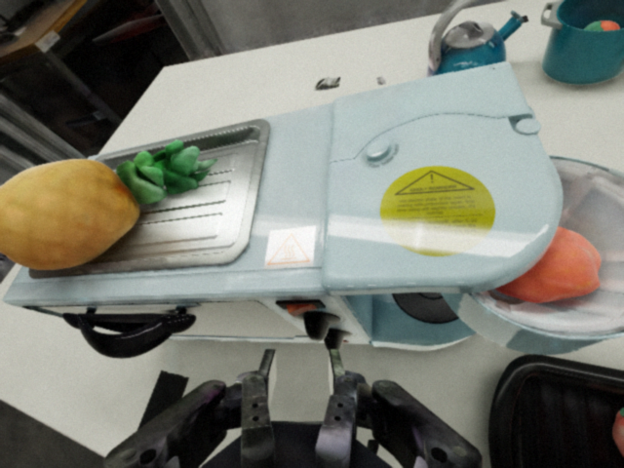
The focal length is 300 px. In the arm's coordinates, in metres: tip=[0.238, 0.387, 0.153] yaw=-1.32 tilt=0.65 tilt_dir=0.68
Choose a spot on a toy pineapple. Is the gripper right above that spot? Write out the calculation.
Toy pineapple: pixel (66, 224)
Going straight down, the gripper lands at: (348, 383)
Error right in the image ≈ -0.153 m
Error up in the image ≈ 0.088 m
Image right, in the arm's axes = (cos(yaw), sin(yaw)) = (cos(-1.32), sin(-1.32)) = (0.248, -0.969)
Image up, in the arm's axes = (-sin(yaw), cos(yaw)) = (0.969, 0.248)
Move = error right × image right + error up × image up = -0.153 × (0.248, -0.969) + 0.088 × (0.969, 0.248) = (0.047, 0.170) m
New position = tip + move = (0.238, 0.387) + (0.047, 0.170) = (0.285, 0.557) m
Length of the move = √(0.047² + 0.170²) = 0.176 m
Lined up (within 0.02 m)? 0.176 ≥ 0.02, so no
